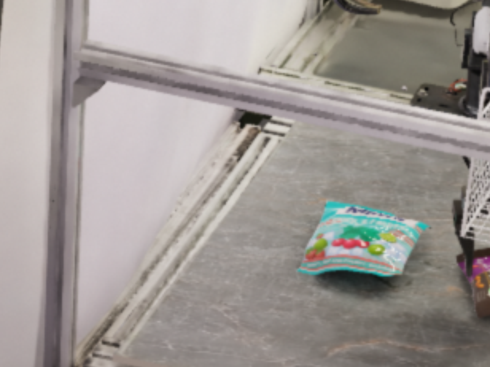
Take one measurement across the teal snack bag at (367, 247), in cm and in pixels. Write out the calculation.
True span ~ 12.2 cm
Edges: (313, 234), (406, 257)
Span in the image = sqrt((406 - 313)**2 + (257 - 234)**2) = 96 px
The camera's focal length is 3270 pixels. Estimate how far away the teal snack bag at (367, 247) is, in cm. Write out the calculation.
Distance from the camera = focal length * true span / span in the image = 3270 * 12.2 / 96 = 415.6 cm
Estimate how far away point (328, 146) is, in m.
4.214
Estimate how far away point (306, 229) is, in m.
4.009
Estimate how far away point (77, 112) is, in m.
3.547
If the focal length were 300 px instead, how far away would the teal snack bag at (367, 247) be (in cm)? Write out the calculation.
Distance from the camera = focal length * true span / span in the image = 300 * 12.2 / 96 = 38.1 cm
